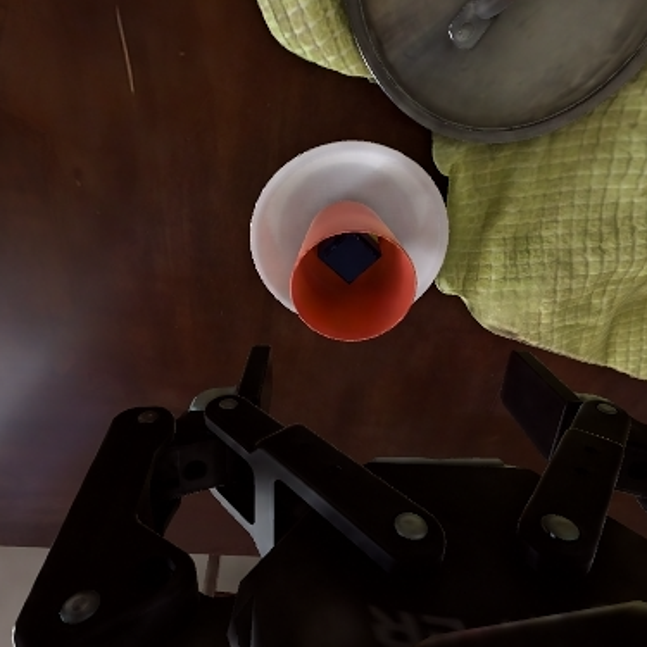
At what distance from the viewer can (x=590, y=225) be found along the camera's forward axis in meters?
0.314

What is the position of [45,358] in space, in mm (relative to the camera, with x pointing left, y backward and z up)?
(250, -405, -31)

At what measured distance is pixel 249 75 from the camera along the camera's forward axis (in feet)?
0.927

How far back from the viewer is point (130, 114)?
294 millimetres

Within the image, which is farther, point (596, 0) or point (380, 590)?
point (596, 0)

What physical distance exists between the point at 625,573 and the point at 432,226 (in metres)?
0.262

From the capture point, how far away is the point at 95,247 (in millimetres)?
346

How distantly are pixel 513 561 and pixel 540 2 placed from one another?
0.286 m

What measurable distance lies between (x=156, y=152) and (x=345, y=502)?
0.298 meters

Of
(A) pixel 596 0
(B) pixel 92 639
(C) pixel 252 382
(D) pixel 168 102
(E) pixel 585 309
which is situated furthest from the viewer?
(E) pixel 585 309

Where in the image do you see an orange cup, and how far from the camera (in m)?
(326,294), 0.319 m

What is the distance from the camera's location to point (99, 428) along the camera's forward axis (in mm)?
456

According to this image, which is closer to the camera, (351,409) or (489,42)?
(489,42)

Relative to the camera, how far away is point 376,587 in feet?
0.232

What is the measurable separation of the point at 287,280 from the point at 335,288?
3.8cm

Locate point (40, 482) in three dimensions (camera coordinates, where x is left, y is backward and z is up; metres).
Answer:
(0.314, -0.501, -0.176)

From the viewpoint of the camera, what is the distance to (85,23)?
267 mm

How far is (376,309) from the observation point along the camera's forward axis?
0.994ft
